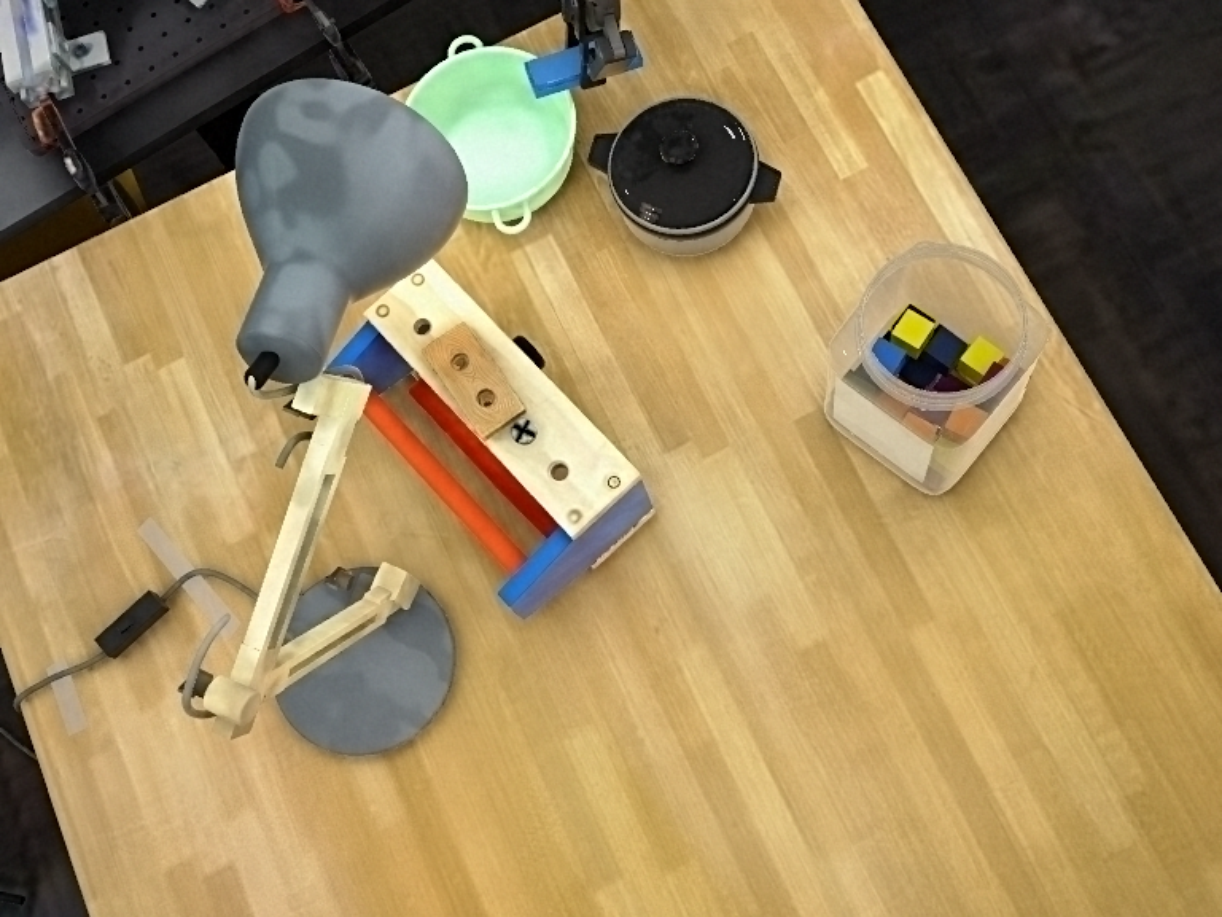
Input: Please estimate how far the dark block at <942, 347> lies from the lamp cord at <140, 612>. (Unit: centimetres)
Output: 69
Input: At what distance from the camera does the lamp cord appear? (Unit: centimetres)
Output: 121
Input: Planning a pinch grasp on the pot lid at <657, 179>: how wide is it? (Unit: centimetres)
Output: 12
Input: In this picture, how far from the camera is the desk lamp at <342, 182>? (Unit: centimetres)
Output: 87
